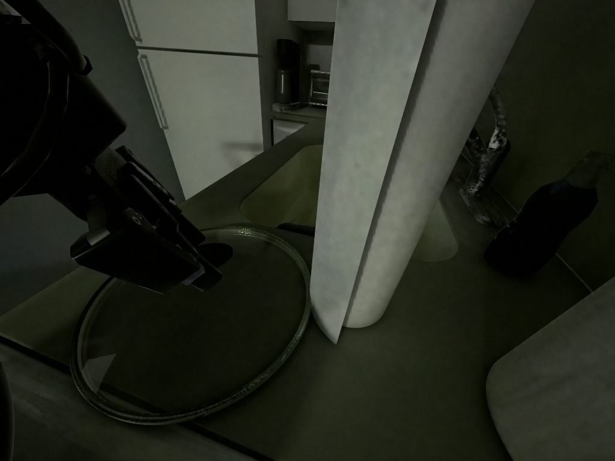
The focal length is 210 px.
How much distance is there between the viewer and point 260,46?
105.5 centimetres

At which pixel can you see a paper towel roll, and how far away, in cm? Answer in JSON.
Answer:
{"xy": [385, 60], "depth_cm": 8.3}

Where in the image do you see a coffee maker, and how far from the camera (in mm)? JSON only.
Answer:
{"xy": [285, 48], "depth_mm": 1140}

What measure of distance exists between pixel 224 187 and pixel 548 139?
643mm

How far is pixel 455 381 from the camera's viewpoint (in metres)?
0.190

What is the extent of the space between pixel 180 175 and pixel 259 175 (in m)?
1.447

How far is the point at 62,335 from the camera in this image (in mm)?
203

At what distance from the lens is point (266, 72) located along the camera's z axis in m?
1.172

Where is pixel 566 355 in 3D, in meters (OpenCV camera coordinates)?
(0.150, 0.072, 0.125)

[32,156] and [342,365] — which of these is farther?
[342,365]

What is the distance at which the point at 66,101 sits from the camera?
7.0 centimetres

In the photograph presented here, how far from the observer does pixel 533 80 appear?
48.8cm

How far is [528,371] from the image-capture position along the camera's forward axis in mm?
145

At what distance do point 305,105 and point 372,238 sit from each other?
168.4 centimetres

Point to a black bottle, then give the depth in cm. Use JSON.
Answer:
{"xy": [543, 238], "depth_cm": 26.2}

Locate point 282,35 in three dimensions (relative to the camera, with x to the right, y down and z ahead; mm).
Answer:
(-144, -1131, 1241)

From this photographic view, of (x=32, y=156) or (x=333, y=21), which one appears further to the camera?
(x=333, y=21)

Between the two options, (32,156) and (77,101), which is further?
(77,101)

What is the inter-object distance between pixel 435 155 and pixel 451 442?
0.205m

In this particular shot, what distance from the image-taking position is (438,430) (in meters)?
0.163
